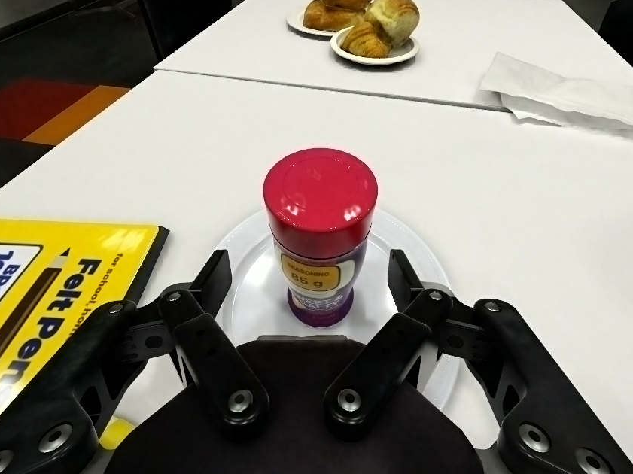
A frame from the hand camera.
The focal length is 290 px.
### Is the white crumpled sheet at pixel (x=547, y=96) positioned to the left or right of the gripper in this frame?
Right.

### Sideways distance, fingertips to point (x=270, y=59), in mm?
77 millimeters to the left.

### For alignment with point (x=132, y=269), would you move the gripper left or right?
Left.

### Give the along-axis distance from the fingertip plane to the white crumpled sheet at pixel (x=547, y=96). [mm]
262 millimeters.

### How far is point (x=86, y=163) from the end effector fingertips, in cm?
29.6 centimeters.

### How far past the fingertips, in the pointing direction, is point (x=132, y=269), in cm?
3.4 centimeters.

